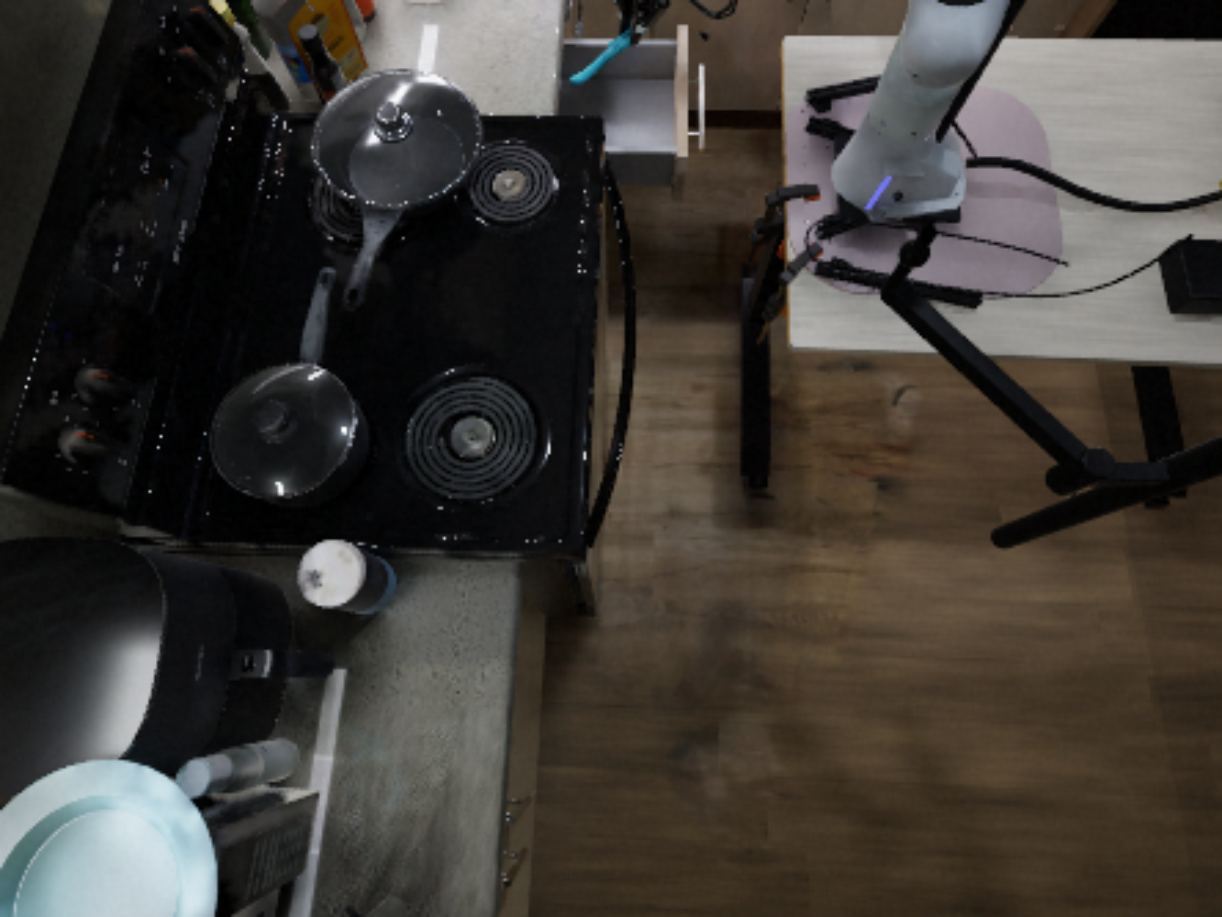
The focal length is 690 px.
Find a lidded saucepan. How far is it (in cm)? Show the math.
Location: (298, 441)
Endpoints: (231, 483), (335, 378)
Apparent size = √((335 − 231)² + (483 − 378)²) = 148 px
Physical size ≈ 19.0 cm
Distance from the camera = focal length × physical size / apparent size = 690 × 19.0 / 148 = 88.6 cm
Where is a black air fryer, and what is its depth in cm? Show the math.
Location: (177, 673)
Endpoints: (112, 539), (112, 759)
Apparent size = 759 − 539 = 220 px
Physical size ≈ 22.1 cm
Distance from the camera = focal length × physical size / apparent size = 690 × 22.1 / 220 = 69.3 cm
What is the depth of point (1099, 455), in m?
0.68
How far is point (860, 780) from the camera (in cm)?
169.7
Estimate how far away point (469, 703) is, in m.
0.95
